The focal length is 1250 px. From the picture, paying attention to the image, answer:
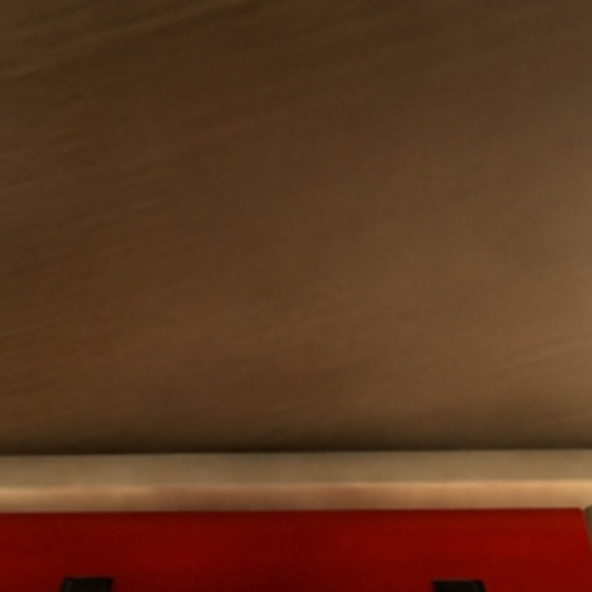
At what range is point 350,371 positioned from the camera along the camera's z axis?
0.222 meters

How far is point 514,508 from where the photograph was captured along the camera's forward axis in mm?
231

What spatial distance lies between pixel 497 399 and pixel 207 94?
0.081 meters

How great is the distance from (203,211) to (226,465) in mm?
55

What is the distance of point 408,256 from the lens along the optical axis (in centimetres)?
20.6

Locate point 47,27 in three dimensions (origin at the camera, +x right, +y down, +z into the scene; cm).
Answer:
(-3.6, -3.8, 17.9)

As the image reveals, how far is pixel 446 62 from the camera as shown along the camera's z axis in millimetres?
184

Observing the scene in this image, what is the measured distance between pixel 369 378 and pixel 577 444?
43 millimetres

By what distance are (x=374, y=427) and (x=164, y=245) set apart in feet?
0.183

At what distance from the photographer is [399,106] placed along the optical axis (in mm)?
188

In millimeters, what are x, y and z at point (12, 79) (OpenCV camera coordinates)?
(-42, -32, 184)

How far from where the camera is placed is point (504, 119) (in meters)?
0.190

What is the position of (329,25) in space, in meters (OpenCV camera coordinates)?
(0.005, -0.039, 0.180)

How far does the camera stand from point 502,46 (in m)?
0.182

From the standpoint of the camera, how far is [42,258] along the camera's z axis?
205 mm

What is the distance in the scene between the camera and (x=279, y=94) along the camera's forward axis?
0.613 feet

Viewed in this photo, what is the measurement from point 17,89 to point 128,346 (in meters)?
0.052
